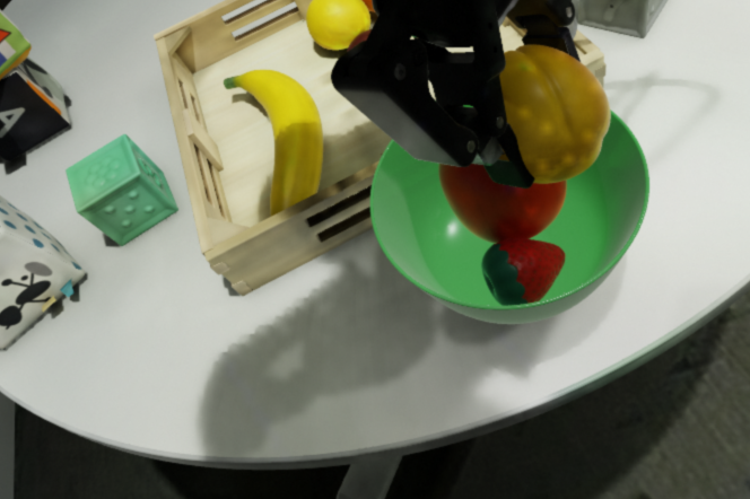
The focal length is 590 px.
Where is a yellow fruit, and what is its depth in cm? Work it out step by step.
Position in the image: (563, 143)
Endpoints: (531, 45), (582, 172)
Apparent span = sqrt((582 - 531)^2 + (172 - 45)^2) = 137 px
Real span: about 6.0 cm
Depth = focal length * real span / apparent span = 590 * 6.0 / 137 = 25.8 cm
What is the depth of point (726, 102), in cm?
41.4
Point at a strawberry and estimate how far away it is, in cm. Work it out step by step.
Position in the image: (526, 277)
Endpoints: (482, 272), (559, 272)
Apparent span = 559 - 482 = 77 px
Real span: about 4.5 cm
Depth = focal length * real span / apparent span = 590 * 4.5 / 77 = 34.5 cm
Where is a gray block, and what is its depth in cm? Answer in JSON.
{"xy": [620, 17], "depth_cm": 46.7}
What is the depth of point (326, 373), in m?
0.372
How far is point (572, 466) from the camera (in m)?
0.962
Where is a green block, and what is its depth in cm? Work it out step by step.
Position in the image: (129, 207)
Endpoints: (94, 152), (145, 231)
Apparent span = sqrt((145 - 94)^2 + (231 - 152)^2) = 94 px
Real span: about 7.4 cm
Depth = focal length * real span / apparent span = 590 * 7.4 / 94 = 46.4 cm
